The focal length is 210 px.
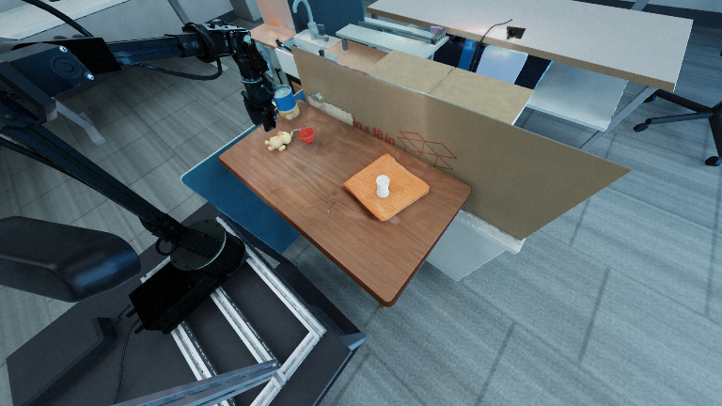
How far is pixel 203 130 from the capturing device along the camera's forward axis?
1836 mm

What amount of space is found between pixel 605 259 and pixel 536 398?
29.09 inches

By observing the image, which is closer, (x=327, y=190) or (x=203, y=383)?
(x=203, y=383)

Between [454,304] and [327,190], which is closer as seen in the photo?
[327,190]

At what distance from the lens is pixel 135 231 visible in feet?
4.48

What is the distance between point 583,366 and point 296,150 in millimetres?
1359

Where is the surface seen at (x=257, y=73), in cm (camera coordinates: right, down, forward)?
(-20.1, -25.0, 41.0)

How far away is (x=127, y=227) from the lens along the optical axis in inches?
54.61

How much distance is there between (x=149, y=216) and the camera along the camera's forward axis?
1.004 ft

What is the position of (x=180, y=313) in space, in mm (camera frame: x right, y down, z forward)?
(-339, 208, 400)

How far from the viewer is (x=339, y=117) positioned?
0.67m

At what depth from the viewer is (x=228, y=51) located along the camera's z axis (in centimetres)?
35.3

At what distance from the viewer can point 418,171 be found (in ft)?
1.77

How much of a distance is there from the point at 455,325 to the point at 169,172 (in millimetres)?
2135

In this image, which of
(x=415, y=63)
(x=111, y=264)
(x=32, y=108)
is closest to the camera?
(x=111, y=264)

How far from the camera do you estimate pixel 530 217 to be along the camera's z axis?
1.507ft

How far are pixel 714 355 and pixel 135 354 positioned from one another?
188.7cm
